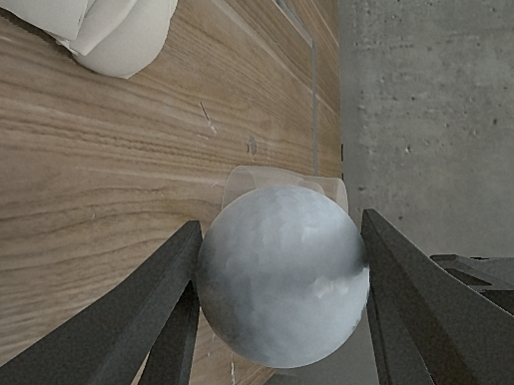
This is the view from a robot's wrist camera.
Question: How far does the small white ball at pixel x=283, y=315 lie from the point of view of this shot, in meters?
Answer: It's 0.086 m away.

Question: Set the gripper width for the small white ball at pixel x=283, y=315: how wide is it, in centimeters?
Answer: My estimate is 3.9 cm.

